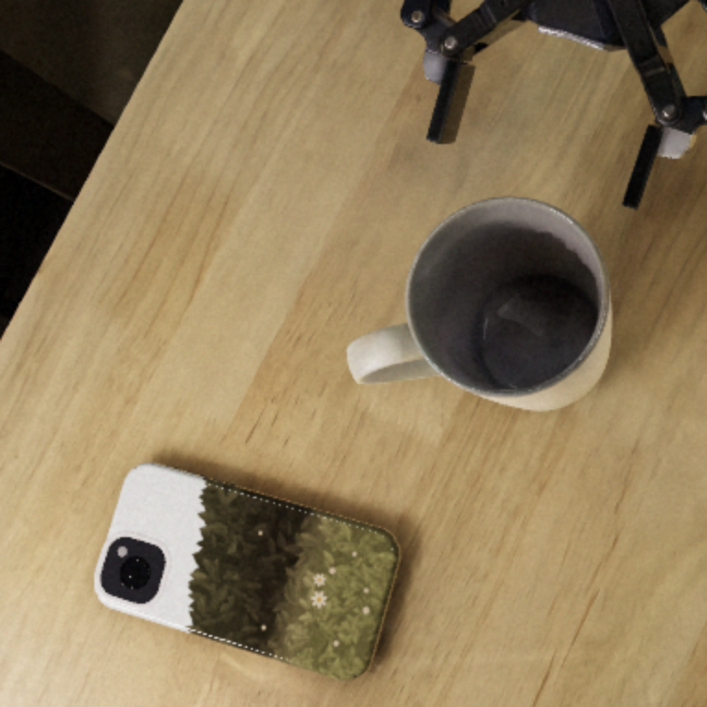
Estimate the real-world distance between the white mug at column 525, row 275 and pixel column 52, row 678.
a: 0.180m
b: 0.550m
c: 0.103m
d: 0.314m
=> d
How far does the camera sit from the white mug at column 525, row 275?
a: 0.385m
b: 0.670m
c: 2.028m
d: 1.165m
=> b
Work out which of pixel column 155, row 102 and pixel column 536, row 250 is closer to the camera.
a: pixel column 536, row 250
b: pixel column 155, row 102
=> a
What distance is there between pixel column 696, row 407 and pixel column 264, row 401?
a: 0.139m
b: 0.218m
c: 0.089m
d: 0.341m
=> b
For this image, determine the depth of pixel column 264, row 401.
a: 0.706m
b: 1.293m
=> a
